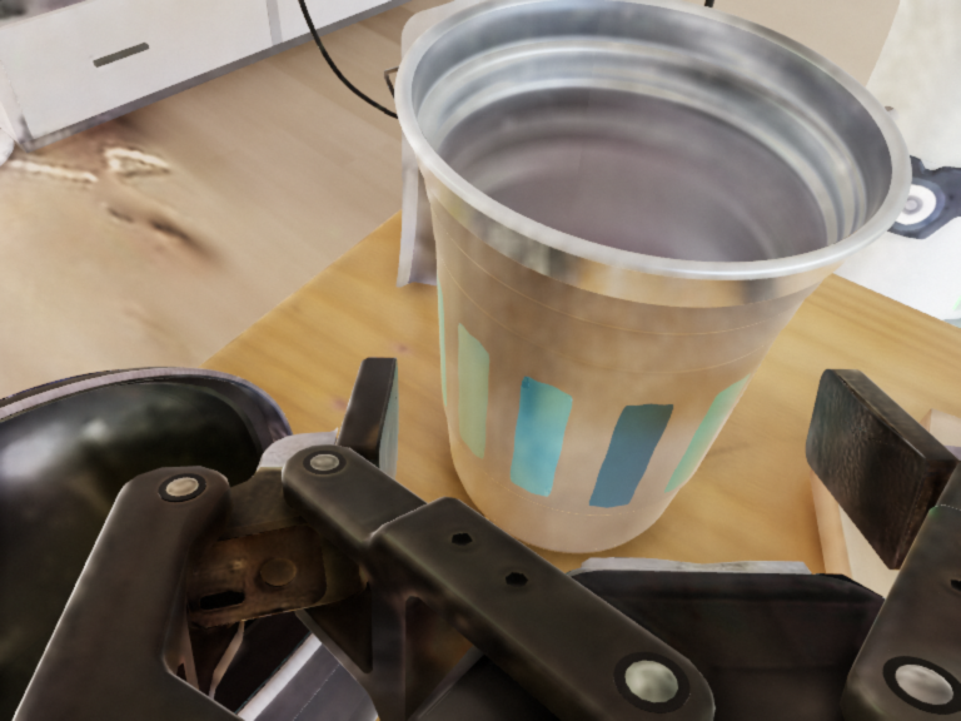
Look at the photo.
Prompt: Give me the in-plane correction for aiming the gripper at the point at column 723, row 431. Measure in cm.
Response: Approximately 5.5 cm right and 5.3 cm down.

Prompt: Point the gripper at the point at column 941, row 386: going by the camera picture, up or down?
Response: In the picture, down.

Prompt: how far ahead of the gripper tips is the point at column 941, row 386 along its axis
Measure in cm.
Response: About 8.8 cm along the axis.

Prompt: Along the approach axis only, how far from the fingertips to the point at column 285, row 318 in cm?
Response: Something like 10.5 cm.

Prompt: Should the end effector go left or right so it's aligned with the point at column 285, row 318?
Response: Left, judging by the image.

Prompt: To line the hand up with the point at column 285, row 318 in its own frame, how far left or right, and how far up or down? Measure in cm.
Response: Go 9.2 cm left and 2.7 cm down.

